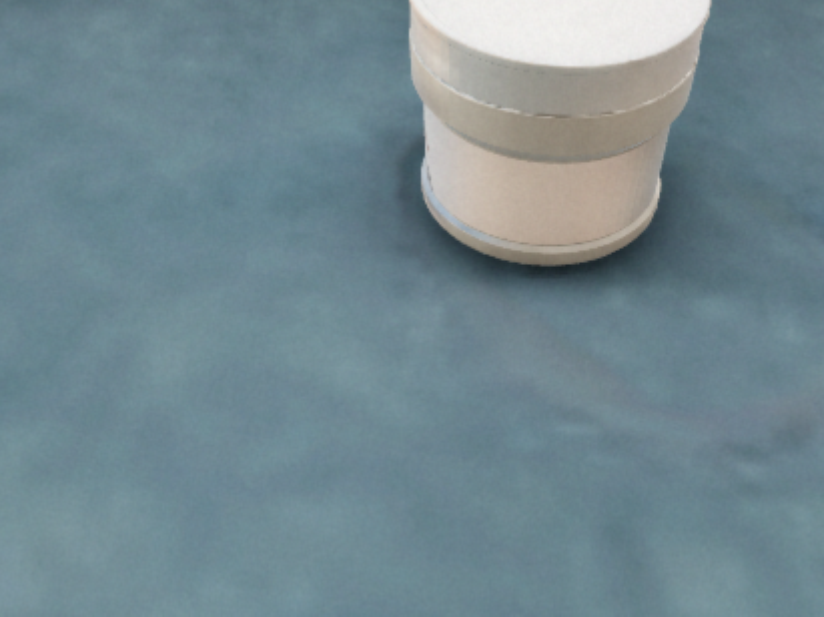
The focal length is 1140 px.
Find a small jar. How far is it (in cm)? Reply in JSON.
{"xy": [594, 175], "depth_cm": 20.2}
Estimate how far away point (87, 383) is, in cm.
19.4
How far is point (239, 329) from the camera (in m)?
0.203
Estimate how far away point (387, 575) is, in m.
0.168
